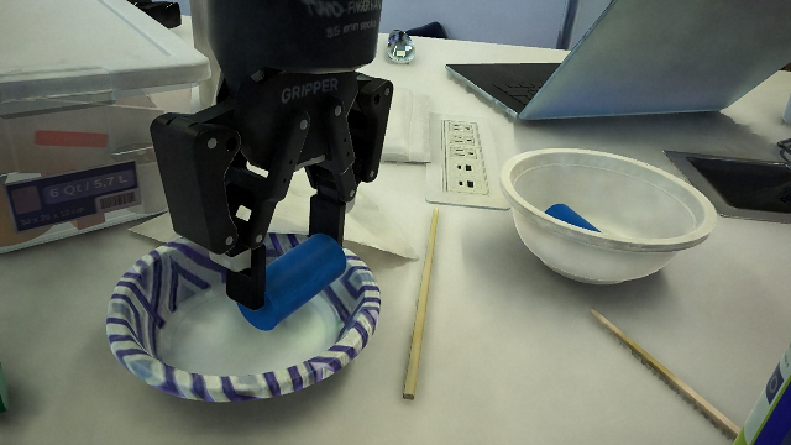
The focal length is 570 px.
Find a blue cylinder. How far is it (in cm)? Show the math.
Position in the image: (296, 284)
Opposite edges: (244, 317), (338, 243)
Size in the image = sqrt((338 - 244)^2 + (317 - 243)^2) = 120 px
Real size: about 6.6 cm
Depth = focal length * real size / size in the image = 570 * 6.6 / 120 = 31.4 cm
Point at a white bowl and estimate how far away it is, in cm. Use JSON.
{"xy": [585, 181], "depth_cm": 49.5}
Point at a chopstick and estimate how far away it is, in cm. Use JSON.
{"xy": [676, 383], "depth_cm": 33.7}
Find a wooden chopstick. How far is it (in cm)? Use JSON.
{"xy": [422, 305], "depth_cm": 38.0}
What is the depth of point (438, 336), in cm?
36.2
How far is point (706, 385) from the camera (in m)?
0.344
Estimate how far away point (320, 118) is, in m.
0.279
